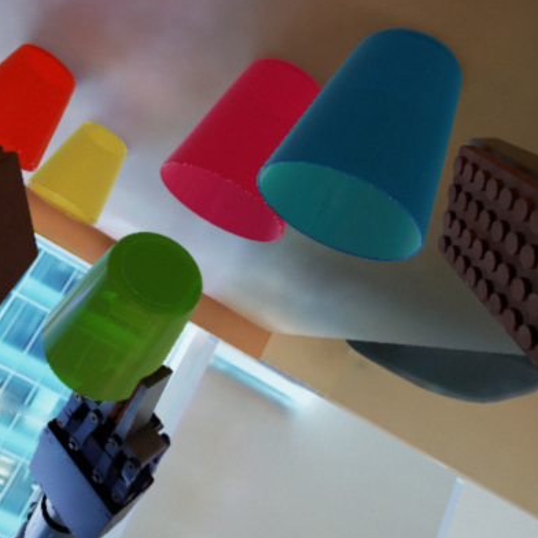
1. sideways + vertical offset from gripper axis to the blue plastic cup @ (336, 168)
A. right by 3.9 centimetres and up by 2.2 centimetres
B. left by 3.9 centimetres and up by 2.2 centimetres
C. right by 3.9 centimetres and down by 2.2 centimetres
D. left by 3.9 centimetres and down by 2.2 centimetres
C
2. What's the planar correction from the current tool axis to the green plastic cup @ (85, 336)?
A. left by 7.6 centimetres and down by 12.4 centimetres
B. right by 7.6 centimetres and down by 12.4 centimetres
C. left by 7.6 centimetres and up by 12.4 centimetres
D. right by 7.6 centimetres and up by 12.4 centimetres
A
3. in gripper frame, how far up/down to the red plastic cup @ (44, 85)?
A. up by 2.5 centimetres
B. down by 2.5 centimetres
B
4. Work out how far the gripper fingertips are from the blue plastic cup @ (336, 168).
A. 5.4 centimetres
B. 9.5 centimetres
B
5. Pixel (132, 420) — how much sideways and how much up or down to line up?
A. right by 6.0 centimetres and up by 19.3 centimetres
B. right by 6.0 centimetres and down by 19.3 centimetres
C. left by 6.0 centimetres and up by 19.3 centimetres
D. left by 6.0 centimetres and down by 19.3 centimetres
D
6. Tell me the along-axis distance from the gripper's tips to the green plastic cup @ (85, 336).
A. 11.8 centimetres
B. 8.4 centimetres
A
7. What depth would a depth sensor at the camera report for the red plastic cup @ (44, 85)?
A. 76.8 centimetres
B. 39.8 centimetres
B
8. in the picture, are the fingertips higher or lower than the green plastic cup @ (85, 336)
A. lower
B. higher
B
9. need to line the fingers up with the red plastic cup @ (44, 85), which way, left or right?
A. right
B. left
B
